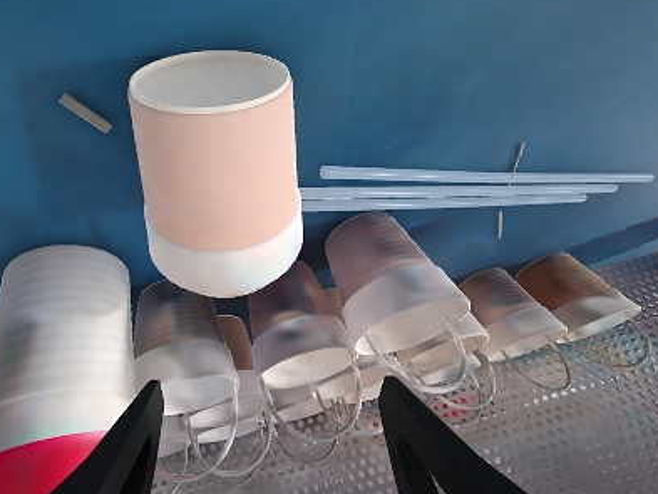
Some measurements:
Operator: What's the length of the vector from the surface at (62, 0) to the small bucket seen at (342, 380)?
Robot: ~33.3 cm
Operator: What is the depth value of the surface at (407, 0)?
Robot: ~14.5 cm
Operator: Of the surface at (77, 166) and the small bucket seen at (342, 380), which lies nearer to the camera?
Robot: the surface at (77, 166)
